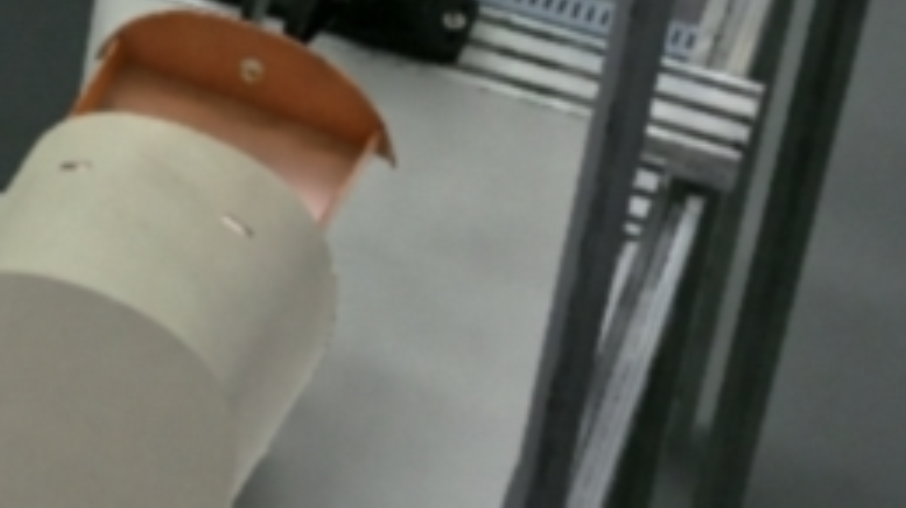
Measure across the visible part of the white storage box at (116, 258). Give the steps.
Real size ≈ 23.5 cm
Edges: (6, 192), (311, 376)
Size in pixels = √((311 − 6)² + (376 − 192)²) = 356 px
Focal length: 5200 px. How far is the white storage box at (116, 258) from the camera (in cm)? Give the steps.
Distance from the camera = focal length × real size / size in pixels = 5200 × 23.5 / 356 = 343.3 cm
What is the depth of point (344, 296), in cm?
366.3
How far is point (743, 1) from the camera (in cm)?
395.6
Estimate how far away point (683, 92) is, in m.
3.850
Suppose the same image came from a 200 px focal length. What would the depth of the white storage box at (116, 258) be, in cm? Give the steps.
Distance from the camera = focal length × real size / size in pixels = 200 × 23.5 / 356 = 13.2 cm
